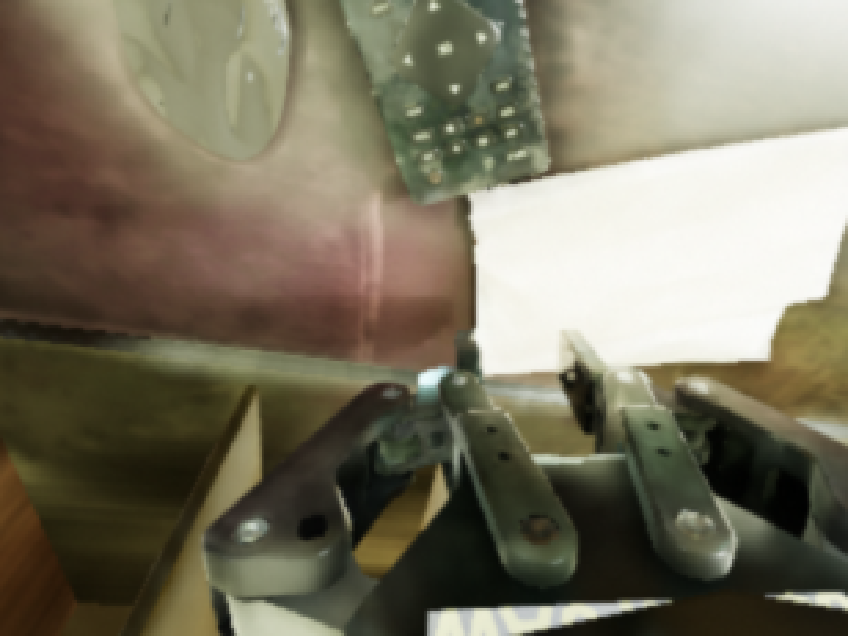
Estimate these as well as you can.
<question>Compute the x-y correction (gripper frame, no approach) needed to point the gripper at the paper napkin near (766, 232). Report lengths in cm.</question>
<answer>You'd move 12.3 cm to the right and 3.7 cm up.</answer>
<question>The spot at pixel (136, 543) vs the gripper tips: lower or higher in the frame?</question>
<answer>The spot at pixel (136, 543) is lower in the frame.</answer>
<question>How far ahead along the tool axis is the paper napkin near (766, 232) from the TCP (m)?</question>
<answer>About 0.044 m.</answer>
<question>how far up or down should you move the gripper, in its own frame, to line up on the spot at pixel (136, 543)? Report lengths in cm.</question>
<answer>The up/down move of the end effector in its own frame that lines it up with the spot at pixel (136, 543) is 18.2 cm down.</answer>
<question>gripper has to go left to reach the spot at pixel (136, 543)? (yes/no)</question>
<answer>yes</answer>
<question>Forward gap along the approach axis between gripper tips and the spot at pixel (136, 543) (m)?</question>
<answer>Roughly 0.097 m.</answer>
